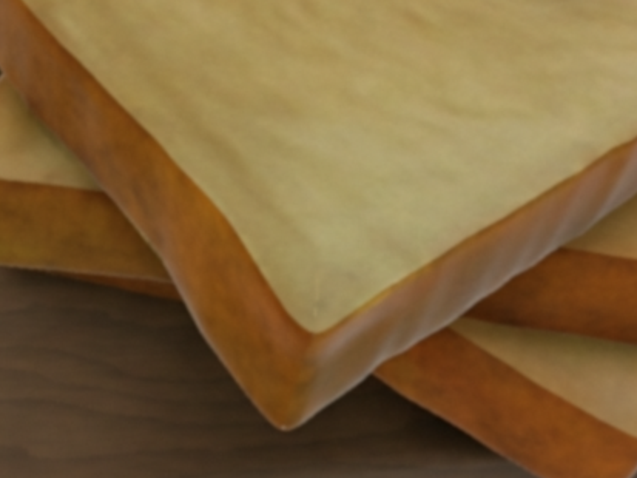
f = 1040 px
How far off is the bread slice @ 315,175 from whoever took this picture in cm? about 10.3 cm
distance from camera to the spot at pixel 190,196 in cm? about 9.9 cm
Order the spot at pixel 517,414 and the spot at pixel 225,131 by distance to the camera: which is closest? the spot at pixel 225,131
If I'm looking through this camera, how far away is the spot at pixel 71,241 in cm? about 11.9 cm
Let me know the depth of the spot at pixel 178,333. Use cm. about 15.2 cm
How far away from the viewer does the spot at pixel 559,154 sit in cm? about 11.2 cm
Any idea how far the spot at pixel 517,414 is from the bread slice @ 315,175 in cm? about 4.5 cm
